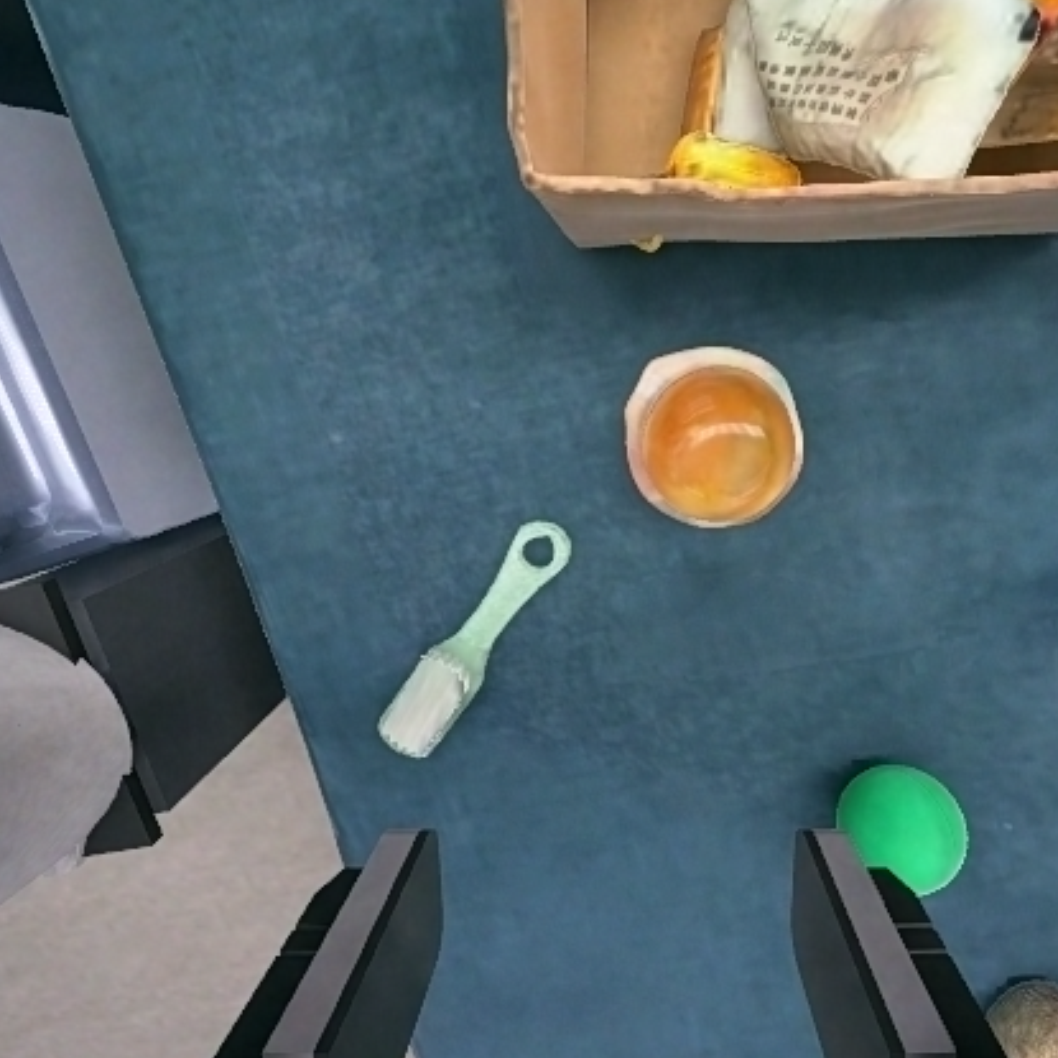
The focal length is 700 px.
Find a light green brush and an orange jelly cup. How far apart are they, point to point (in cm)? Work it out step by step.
Light green brush: at (424, 720), depth ≈ 38.4 cm
Orange jelly cup: at (715, 462), depth ≈ 30.6 cm
Difference in the image plane ≈ 20.3 cm
Depth difference = 38.4 - 30.6 = 7.8 cm
Straight-line distance = sqrt(difference in the image plane^2 + depth difference^2) = sqrt(20.3^2 + 7.8^2) = 21.7 cm
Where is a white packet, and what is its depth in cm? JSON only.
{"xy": [947, 47], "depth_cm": 22.9}
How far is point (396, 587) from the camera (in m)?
0.383
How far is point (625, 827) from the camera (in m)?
0.415
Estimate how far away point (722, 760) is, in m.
0.402
